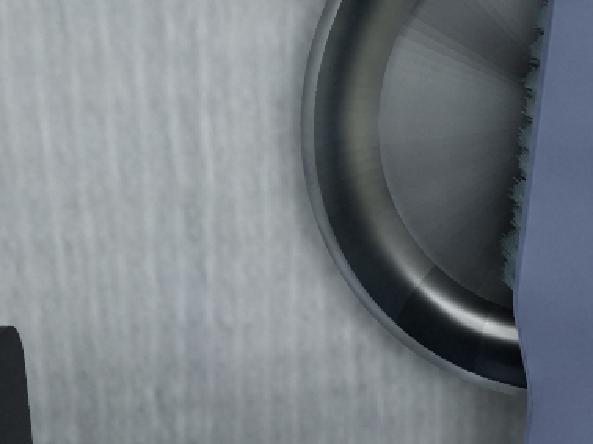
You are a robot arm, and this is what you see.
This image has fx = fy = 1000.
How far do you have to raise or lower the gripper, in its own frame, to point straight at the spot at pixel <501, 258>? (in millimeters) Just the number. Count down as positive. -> 28
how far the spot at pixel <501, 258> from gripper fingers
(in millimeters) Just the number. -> 164
